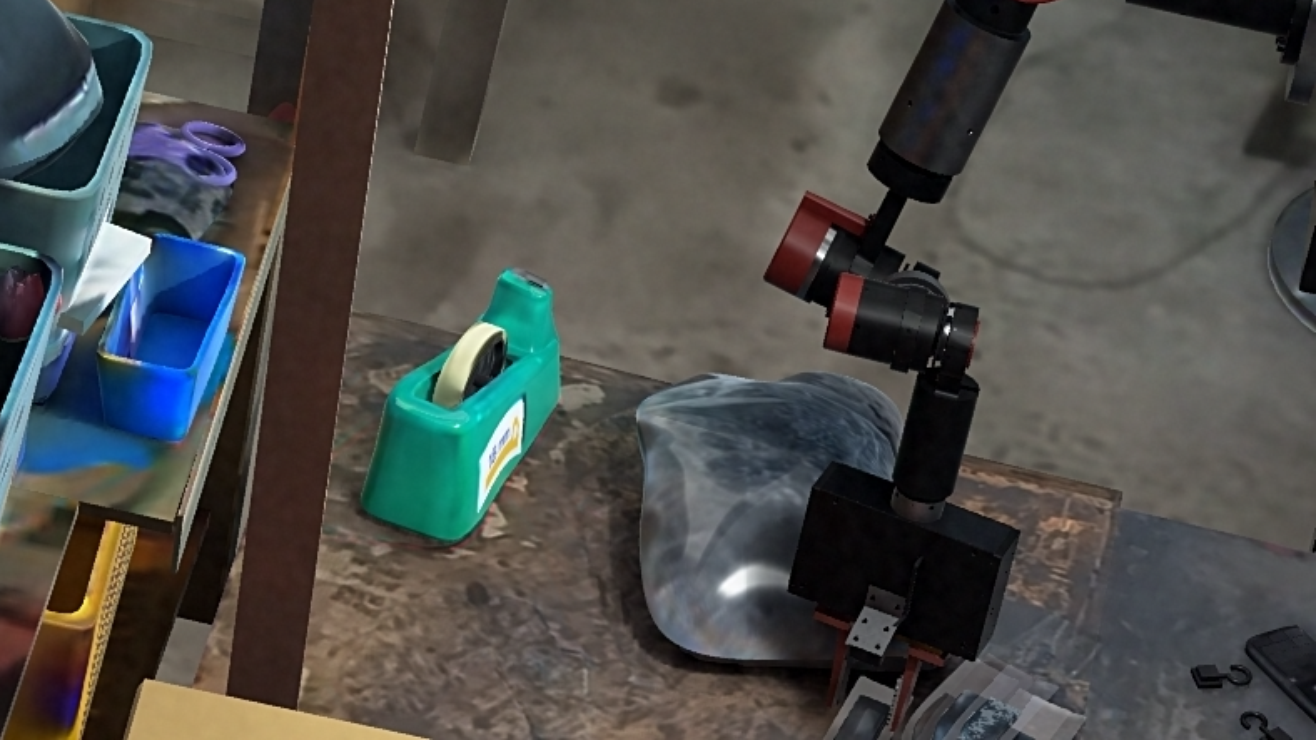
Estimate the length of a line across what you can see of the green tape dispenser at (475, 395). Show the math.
True size: about 21.7 cm
Opposite edges: (389, 524), (549, 287)
Size in pixels = sqrt((549 - 389)^2 + (524 - 287)^2) = 286 px
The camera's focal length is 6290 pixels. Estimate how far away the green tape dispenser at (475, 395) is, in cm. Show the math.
Depth = focal length * true size / size in pixels = 6290 * 21.7 / 286 = 477.2 cm
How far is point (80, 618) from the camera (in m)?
4.277
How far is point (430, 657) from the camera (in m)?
4.422
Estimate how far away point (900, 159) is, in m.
4.478
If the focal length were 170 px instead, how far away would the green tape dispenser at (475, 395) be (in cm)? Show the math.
Depth = focal length * true size / size in pixels = 170 * 21.7 / 286 = 12.9 cm
